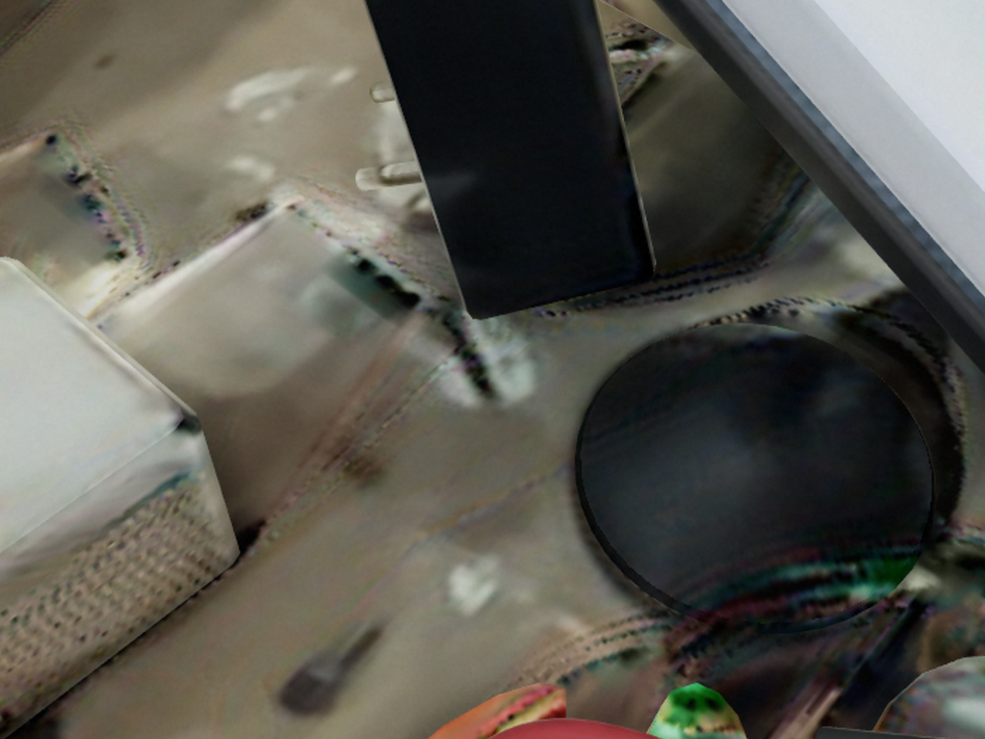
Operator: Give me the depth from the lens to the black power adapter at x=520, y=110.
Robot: approx. 23 centimetres
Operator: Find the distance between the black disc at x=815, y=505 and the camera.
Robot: approx. 24 centimetres
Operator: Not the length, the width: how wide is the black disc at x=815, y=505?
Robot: approx. 6 centimetres
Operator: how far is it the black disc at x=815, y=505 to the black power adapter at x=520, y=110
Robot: approx. 8 centimetres
